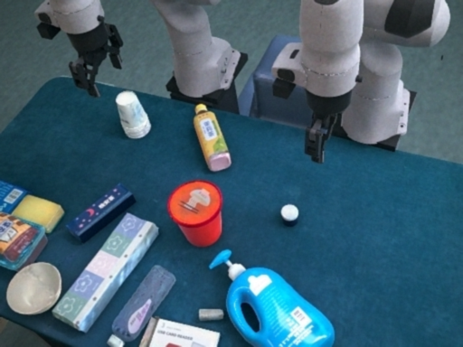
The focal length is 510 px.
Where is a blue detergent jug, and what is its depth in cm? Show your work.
Pixel: (272, 312)
Opposite edges: (242, 336), (289, 284)
Apparent span = sqrt((289 - 242)^2 + (336 - 284)^2) = 70 px
Real span: about 13.7 cm
Distance = focal length * real span / apparent span = 510 * 13.7 / 70 = 99.8 cm
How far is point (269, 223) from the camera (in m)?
1.20
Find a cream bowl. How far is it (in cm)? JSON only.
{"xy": [39, 286], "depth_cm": 116.1}
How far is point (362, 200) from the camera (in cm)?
120.6
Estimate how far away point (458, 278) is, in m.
1.06
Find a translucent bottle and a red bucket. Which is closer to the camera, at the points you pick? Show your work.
Translucent bottle: pixel (127, 329), depth: about 102.8 cm
Red bucket: pixel (200, 239), depth: about 114.4 cm
Compare the depths: 102.8 < 114.4
Answer: translucent bottle
